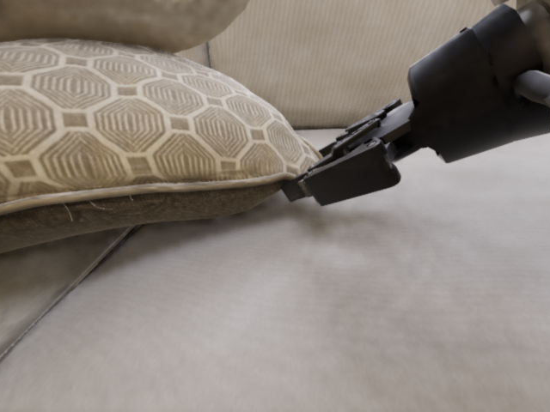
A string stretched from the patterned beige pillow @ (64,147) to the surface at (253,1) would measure 55 centimeters.
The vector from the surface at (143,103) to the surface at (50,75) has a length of 6 centimeters.
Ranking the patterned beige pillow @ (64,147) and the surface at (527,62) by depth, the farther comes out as the patterned beige pillow @ (64,147).
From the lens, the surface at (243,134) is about 18 centimeters away.
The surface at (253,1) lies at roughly 46 centimeters from the camera.
